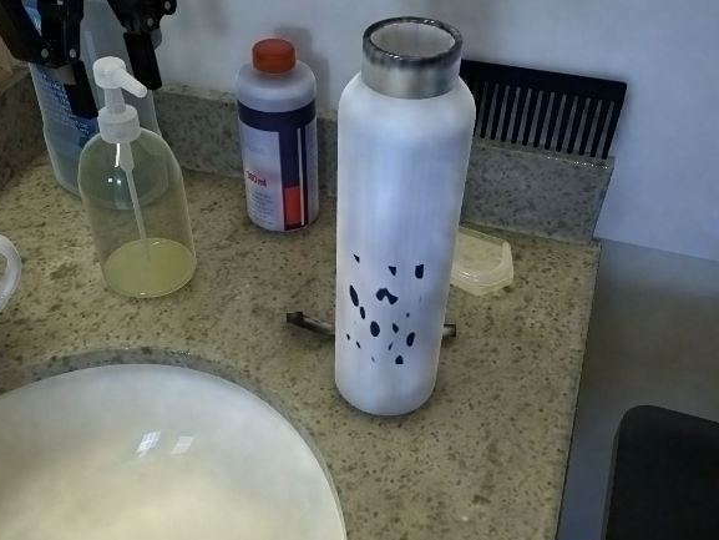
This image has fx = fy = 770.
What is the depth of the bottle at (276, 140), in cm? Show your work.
Physical span ≈ 13.7 cm
Opposite edges: (275, 73), (279, 231)
Span in pixels = √((279 - 275)² + (231 - 73)²) = 158 px
Distance from the camera = focal length · physical span / span in pixels = 770 · 13.7 / 158 = 66.8 cm
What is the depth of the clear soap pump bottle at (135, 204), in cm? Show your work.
Physical span ≈ 18.2 cm
Opposite edges: (99, 58), (159, 296)
Span in pixels = √((159 - 99)² + (296 - 58)²) = 245 px
Distance from the camera = focal length · physical span / span in pixels = 770 · 18.2 / 245 = 57.2 cm
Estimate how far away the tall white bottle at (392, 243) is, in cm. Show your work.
Physical span ≈ 6.9 cm
Opposite edges: (336, 241), (454, 247)
Span in pixels = √((454 - 336)² + (247 - 241)²) = 118 px
Distance from the camera = focal length · physical span / span in pixels = 770 · 6.9 / 118 = 45.0 cm
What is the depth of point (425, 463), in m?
0.509
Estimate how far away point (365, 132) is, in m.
0.388
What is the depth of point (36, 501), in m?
0.621
